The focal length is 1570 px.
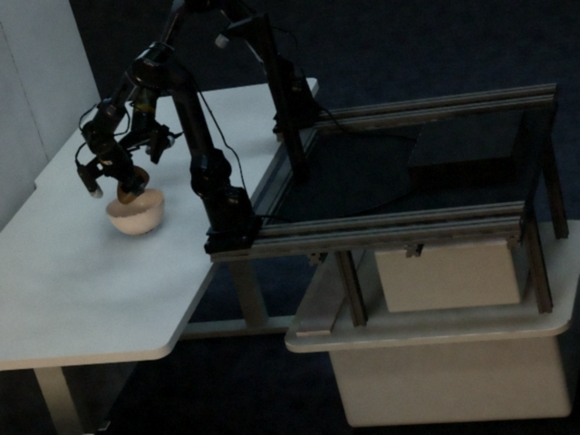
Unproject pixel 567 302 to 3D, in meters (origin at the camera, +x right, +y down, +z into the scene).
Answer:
(0.631, 0.192, 3.565)

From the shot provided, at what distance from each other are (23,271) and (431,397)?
3.346 ft

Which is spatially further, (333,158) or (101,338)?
(333,158)

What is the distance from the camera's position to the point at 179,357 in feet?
15.57

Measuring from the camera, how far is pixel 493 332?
352.8cm

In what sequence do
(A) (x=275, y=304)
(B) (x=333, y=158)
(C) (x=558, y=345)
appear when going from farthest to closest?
(A) (x=275, y=304)
(B) (x=333, y=158)
(C) (x=558, y=345)

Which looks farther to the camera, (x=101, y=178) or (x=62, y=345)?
(x=101, y=178)

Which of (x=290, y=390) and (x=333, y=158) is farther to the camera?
(x=290, y=390)

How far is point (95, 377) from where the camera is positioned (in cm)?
449.1

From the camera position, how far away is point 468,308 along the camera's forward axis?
3645 mm

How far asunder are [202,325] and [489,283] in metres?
1.43

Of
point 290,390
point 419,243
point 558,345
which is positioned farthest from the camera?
point 290,390

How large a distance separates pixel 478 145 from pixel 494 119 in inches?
5.28

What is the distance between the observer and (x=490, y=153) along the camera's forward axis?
11.403 feet

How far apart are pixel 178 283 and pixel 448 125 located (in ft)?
2.41

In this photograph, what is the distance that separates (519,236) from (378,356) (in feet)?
1.88

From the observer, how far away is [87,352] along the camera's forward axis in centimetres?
332.6

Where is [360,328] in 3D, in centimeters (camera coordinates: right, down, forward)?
(16.5, 26.1, 368.4)

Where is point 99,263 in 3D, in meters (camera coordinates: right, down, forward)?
(-0.450, 0.108, 3.701)

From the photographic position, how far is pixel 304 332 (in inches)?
146.03

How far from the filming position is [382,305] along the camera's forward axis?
375.3 cm

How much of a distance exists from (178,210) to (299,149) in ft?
1.19

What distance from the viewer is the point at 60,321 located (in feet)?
11.44
